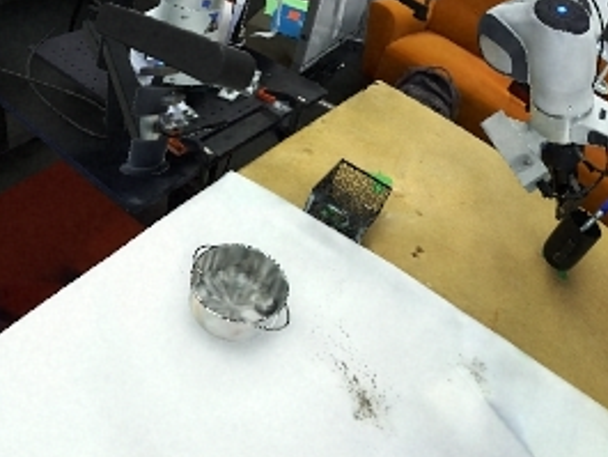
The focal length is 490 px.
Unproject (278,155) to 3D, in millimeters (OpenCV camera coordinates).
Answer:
(-45, -132, 872)

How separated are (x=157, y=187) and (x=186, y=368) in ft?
0.978

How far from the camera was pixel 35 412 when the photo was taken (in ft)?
1.457

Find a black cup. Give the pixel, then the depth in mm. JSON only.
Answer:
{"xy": [563, 258], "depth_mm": 821}

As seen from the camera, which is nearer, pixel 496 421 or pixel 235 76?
pixel 235 76

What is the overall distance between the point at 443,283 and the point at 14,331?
0.622 meters

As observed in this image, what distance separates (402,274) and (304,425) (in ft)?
0.962

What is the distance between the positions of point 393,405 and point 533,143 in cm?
38.1

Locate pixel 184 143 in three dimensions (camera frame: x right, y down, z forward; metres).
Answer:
(-0.190, -0.136, 0.761)

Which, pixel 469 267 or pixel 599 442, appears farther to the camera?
pixel 469 267

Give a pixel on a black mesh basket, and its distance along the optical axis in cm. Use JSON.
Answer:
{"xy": [326, 189], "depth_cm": 84.0}

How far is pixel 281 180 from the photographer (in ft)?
2.707

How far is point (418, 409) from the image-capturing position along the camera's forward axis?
585 millimetres

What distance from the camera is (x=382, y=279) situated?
0.723 m

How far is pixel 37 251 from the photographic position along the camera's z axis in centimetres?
140.2

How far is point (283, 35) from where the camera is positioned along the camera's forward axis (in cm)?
227.2

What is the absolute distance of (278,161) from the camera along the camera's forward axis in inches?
33.80

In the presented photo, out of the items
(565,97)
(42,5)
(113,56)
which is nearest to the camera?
(113,56)

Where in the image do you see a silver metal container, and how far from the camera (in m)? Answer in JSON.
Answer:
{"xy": [228, 304], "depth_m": 0.619}

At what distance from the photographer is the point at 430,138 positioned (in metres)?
1.075
